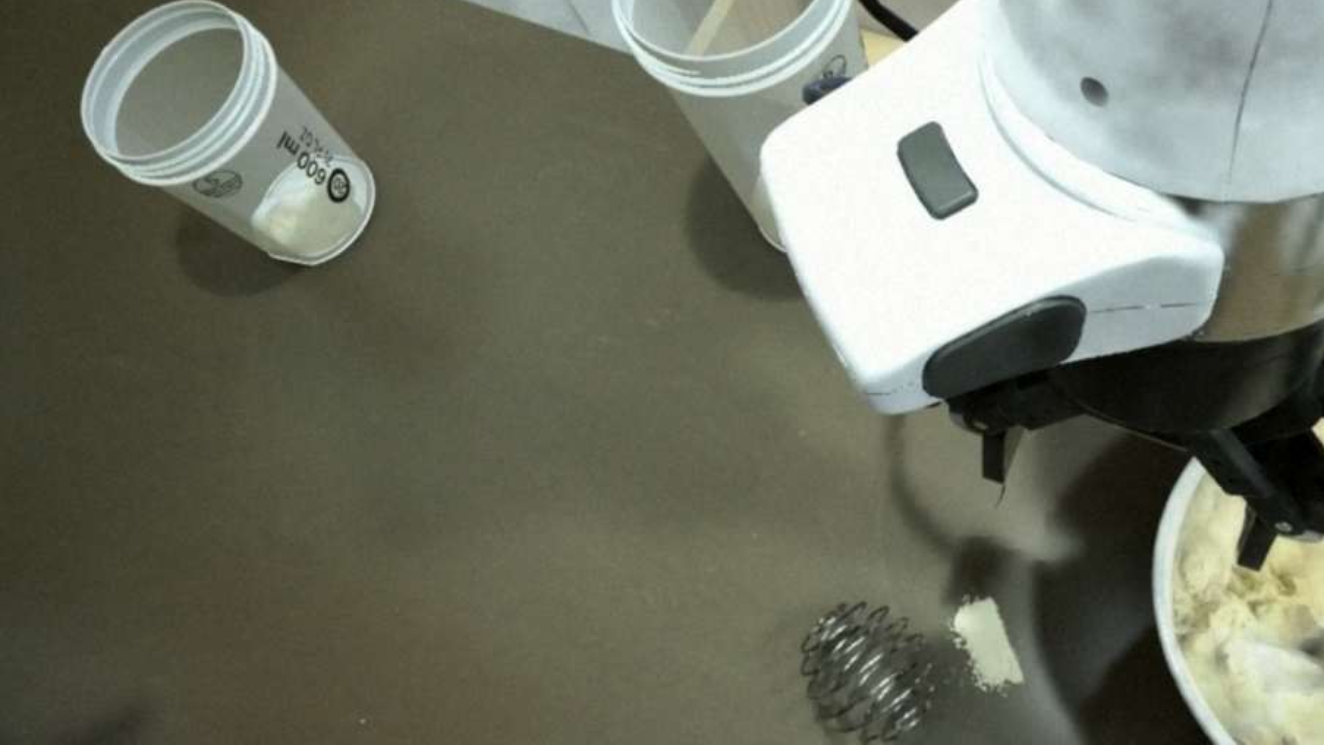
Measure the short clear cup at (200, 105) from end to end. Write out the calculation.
True size ≈ 14.9 cm
Edges: (102, 51), (373, 201)
Size in pixels = sqrt((373 - 102)^2 + (201 - 51)^2) = 310 px
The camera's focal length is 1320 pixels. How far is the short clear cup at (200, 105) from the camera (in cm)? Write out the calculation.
Distance = focal length * true size / size in pixels = 1320 * 14.9 / 310 = 63.4 cm
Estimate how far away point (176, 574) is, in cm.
65.4
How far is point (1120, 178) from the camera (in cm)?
22.2
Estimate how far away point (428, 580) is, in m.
0.618
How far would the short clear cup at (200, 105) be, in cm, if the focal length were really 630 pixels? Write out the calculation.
Distance = focal length * true size / size in pixels = 630 * 14.9 / 310 = 30.3 cm
